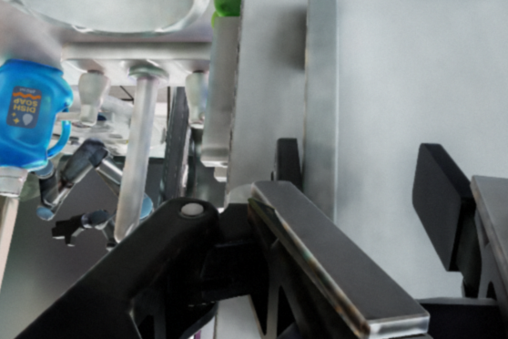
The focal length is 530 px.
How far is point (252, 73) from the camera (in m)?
0.208
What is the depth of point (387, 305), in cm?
7.2
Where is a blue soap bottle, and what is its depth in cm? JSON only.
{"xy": [31, 100], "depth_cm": 49.8}
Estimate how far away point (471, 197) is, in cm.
13.1
